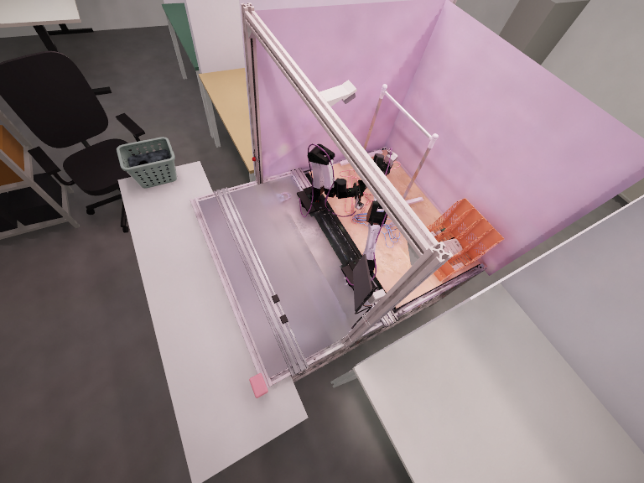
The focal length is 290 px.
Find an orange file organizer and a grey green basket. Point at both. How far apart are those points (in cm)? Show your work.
Orange file organizer: pixel (473, 217), depth: about 173.1 cm
Grey green basket: pixel (124, 152), depth: about 173.5 cm
Gap across the image: about 215.7 cm
Depth gap = 173.5 - 173.1 = 0.4 cm
Total distance = sqrt(gap across the image^2 + depth gap^2) = sqrt(215.7^2 + 0.4^2) = 215.7 cm
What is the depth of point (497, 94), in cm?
143.5
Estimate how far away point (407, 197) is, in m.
2.044
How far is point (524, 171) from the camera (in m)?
1.448
